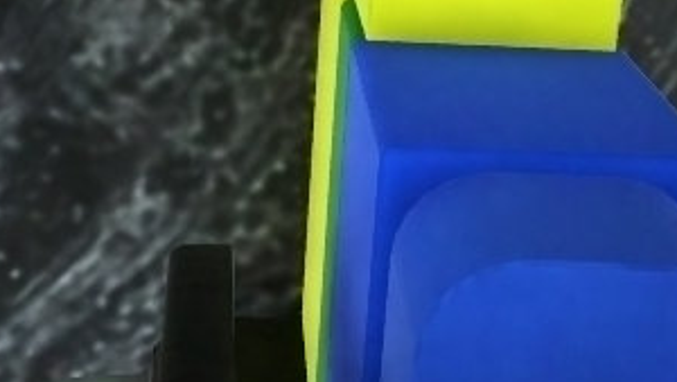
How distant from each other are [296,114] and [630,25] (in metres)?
0.053

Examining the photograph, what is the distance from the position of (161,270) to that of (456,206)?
119 mm

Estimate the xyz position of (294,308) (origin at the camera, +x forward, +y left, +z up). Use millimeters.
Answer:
(244, 7, -19)

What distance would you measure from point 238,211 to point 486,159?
0.108 m

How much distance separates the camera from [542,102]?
0.148m

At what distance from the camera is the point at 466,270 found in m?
0.117

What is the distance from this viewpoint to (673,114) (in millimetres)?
147

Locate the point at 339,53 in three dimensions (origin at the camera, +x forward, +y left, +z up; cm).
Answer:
(18.4, 0.0, 1.7)

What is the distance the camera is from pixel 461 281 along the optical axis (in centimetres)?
11.6

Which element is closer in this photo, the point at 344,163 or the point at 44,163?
the point at 344,163

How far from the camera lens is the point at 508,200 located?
127 mm

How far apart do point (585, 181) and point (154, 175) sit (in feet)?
0.372

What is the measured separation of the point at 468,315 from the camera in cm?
11.6

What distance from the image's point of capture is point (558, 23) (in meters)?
0.167

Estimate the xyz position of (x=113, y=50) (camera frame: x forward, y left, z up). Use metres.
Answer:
(0.226, 0.035, 0.022)

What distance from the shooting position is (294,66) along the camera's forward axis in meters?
0.229

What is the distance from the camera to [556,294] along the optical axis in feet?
0.382

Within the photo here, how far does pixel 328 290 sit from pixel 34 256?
0.069m

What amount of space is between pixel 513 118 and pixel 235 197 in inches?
3.92
